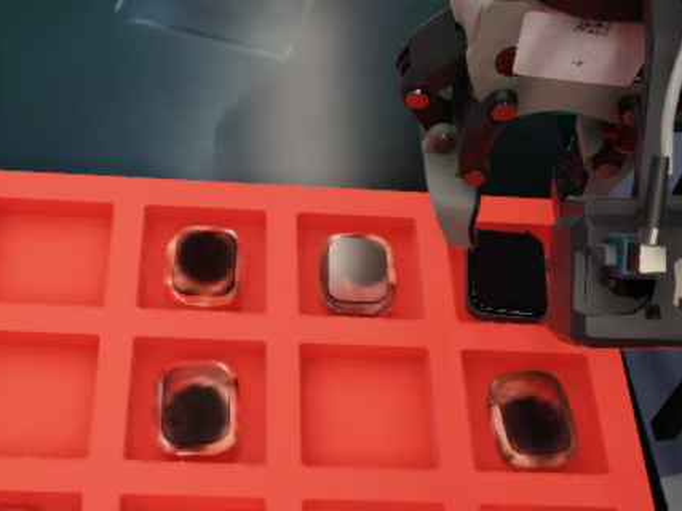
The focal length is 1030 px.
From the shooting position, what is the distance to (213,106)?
50.3 centimetres

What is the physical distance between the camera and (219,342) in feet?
1.327

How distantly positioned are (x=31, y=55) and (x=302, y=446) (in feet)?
0.826

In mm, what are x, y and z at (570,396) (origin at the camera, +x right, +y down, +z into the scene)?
(93, 57, 414)

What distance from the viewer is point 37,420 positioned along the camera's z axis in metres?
0.390

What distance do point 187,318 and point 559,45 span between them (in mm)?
183

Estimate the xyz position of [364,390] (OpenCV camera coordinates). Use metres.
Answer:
(0.010, 0.054, 0.408)

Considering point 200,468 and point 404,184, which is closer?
point 200,468

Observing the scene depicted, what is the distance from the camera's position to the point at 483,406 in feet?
1.341

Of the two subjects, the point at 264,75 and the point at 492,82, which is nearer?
the point at 492,82

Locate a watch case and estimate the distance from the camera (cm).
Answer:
(527,423), 39.5 cm

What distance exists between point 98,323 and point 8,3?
21.6cm

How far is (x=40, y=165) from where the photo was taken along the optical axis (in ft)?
1.552

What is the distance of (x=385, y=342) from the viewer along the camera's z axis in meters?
0.408

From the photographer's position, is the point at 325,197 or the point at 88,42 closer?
the point at 325,197

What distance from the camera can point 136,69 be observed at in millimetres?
512

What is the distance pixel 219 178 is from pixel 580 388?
0.619 ft

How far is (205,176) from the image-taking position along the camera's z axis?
1.567 feet
